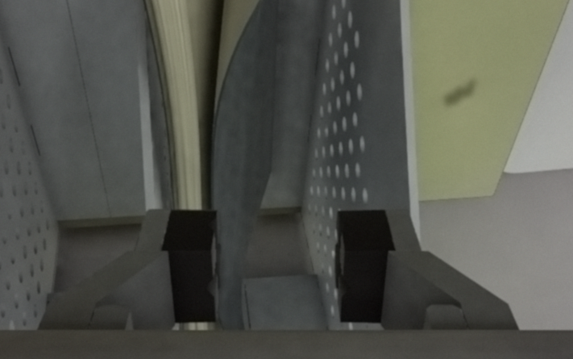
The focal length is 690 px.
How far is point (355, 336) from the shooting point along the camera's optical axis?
3.76 inches

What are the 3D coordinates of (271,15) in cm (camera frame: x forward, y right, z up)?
(33.3, -0.7, 7.8)

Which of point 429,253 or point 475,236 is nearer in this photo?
point 429,253

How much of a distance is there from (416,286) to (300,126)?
0.294 m

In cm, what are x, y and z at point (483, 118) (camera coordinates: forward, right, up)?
(43.6, 12.3, 3.8)

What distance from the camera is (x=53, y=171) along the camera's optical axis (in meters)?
0.410

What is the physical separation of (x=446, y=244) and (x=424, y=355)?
386mm

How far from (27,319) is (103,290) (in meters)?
0.264

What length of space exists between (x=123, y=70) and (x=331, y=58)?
0.110 meters

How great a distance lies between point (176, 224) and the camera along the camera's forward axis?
135 mm

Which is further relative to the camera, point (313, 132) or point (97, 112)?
point (313, 132)

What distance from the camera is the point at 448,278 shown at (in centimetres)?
12.0

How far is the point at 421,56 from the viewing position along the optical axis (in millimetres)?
395

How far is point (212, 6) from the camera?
0.219 metres

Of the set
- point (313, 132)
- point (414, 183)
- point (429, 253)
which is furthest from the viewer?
point (313, 132)

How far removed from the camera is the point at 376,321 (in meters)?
0.137

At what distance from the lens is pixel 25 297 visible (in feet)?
1.155

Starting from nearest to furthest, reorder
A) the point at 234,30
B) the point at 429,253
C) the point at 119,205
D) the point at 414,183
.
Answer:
the point at 429,253, the point at 234,30, the point at 414,183, the point at 119,205

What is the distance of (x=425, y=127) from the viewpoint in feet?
1.427

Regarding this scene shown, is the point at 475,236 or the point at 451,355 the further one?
the point at 475,236

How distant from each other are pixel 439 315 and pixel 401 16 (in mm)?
140

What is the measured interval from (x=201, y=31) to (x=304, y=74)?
18.1cm

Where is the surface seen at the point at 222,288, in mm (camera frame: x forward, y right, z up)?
(304, -28, -48)
